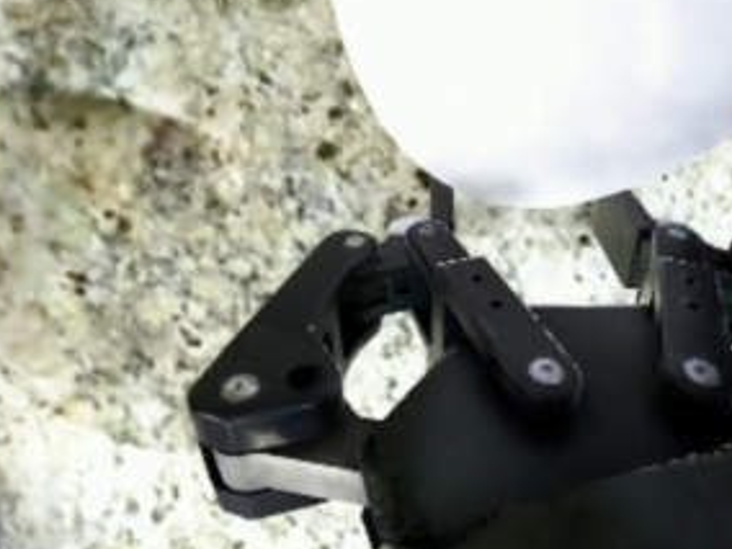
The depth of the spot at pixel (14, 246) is 8 inches.
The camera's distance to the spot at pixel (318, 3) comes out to 7 inches.
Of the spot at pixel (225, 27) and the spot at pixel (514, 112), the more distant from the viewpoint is the spot at pixel (225, 27).
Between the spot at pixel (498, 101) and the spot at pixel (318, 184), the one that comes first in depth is the spot at pixel (498, 101).
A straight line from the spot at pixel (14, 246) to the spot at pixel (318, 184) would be 5 inches long.
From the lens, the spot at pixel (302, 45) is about 7 inches away.
